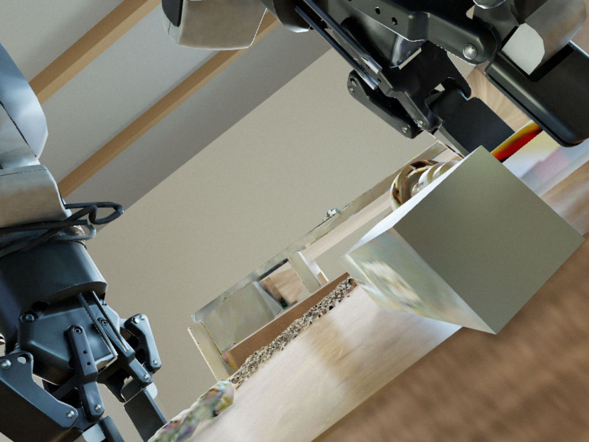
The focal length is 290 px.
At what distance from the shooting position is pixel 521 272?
69 millimetres

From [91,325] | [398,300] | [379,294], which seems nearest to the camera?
[398,300]

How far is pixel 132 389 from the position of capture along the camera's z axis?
0.781 feet

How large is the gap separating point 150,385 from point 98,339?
2.35 inches

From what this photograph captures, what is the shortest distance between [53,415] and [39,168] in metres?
0.157

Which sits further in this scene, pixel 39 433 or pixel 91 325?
pixel 91 325

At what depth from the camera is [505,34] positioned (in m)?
0.087

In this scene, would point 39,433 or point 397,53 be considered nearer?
point 397,53

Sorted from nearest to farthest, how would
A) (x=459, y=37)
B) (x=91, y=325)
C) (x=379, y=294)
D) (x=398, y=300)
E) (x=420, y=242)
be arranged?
(x=420, y=242) < (x=459, y=37) < (x=398, y=300) < (x=379, y=294) < (x=91, y=325)

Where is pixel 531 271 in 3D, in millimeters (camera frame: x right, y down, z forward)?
(56, 12, 69)

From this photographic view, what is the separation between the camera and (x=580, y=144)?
103 millimetres

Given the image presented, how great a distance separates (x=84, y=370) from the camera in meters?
0.200

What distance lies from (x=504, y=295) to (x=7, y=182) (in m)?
0.264

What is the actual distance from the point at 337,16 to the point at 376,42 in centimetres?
2.9

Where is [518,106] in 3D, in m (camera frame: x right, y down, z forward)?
(0.074, -0.038, 0.096)

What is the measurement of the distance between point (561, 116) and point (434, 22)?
1.96 inches

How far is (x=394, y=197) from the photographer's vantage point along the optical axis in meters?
0.481

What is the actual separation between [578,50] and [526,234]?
0.222ft

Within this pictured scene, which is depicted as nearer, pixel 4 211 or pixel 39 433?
pixel 39 433

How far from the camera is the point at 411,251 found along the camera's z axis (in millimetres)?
72

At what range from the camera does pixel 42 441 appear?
0.559 feet

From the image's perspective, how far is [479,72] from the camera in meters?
0.167

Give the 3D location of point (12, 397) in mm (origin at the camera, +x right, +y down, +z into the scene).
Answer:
(-159, 99, 164)
